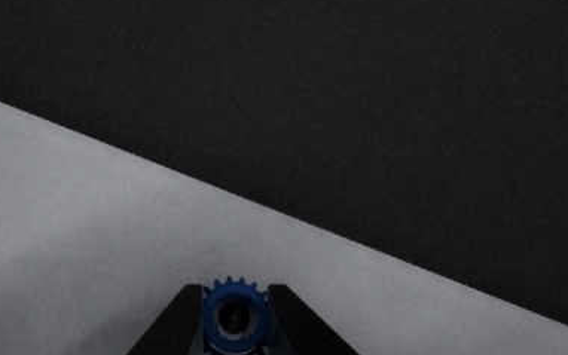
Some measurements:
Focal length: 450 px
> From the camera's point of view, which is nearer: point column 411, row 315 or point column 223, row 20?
point column 411, row 315
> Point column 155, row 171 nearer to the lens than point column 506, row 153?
Yes
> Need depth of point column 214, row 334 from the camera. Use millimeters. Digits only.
97
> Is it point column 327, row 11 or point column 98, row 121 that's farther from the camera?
point column 327, row 11
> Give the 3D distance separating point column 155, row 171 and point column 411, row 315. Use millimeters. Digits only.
88
